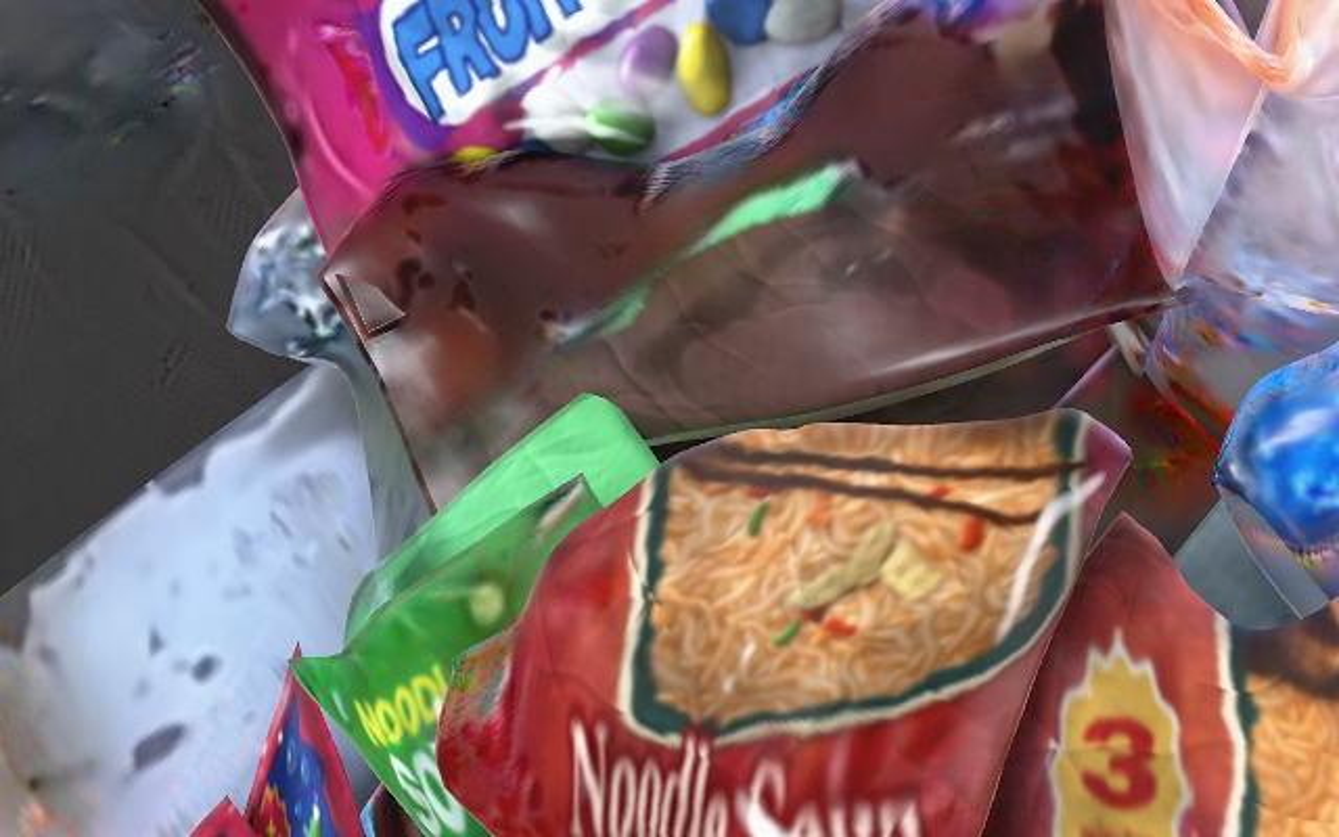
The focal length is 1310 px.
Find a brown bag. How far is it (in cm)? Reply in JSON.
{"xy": [823, 262], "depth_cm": 37.5}
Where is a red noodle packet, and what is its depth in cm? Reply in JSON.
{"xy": [802, 668], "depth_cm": 26.4}
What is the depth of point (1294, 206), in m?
0.290
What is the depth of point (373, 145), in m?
0.421
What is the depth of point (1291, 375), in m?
0.277
